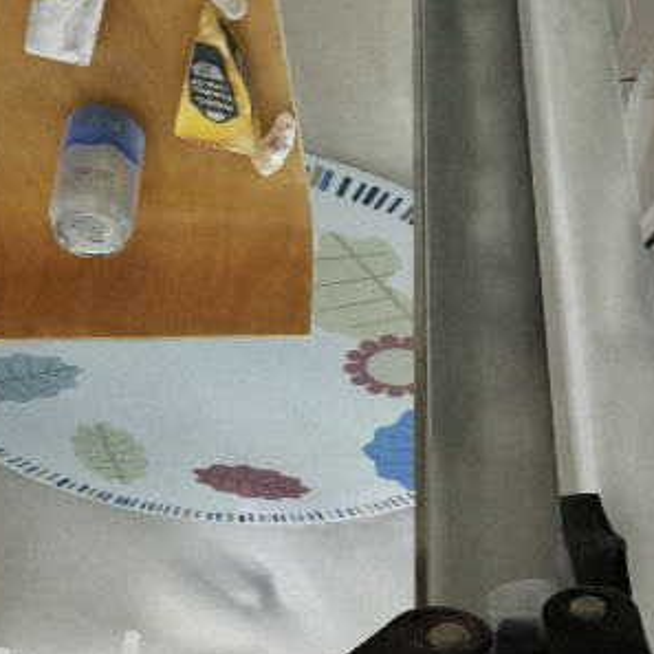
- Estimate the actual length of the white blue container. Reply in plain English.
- It measures roughly 129 mm.
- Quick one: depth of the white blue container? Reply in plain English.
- Roughly 801 mm.
